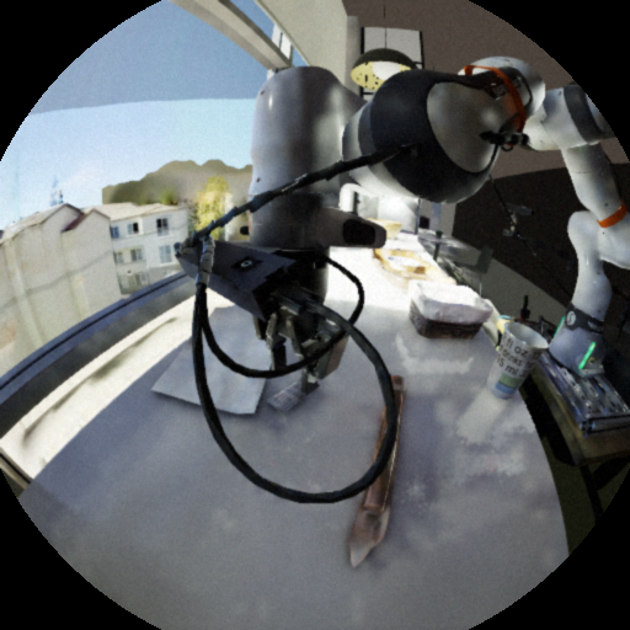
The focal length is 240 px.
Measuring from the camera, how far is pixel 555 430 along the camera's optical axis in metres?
0.293

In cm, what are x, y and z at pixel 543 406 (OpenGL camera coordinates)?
(54.7, -22.0, -36.3)

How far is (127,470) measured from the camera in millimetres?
178

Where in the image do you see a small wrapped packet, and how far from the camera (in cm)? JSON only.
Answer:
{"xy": [284, 399], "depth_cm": 31.1}

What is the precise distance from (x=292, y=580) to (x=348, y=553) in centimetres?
5.7

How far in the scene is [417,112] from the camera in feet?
0.294

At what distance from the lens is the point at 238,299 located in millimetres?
147

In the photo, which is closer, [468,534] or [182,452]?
[468,534]

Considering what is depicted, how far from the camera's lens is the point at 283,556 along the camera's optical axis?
0.135m

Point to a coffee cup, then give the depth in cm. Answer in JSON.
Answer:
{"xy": [526, 345], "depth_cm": 25.5}

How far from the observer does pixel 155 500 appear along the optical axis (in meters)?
0.159

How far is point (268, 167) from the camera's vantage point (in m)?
0.170

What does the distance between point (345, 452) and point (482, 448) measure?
0.191 metres

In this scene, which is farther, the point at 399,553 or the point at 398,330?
the point at 398,330

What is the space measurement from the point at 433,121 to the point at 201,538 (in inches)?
14.13

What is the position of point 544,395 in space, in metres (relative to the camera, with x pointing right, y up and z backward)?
(0.554, -0.195, -0.371)

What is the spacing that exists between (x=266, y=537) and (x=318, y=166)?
0.329 m

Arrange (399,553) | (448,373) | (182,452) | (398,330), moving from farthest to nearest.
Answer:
(398,330) → (448,373) → (182,452) → (399,553)

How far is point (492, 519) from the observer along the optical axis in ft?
0.464

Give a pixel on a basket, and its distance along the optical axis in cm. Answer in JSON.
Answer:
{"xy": [463, 305], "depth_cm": 43.5}
